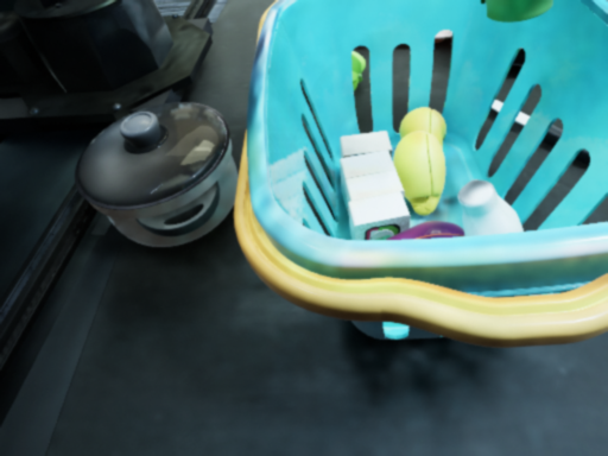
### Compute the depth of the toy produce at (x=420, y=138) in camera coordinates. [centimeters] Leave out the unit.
28.4

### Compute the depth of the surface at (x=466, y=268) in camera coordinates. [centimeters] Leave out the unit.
13.8

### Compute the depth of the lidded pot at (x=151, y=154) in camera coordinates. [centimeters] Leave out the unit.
28.7

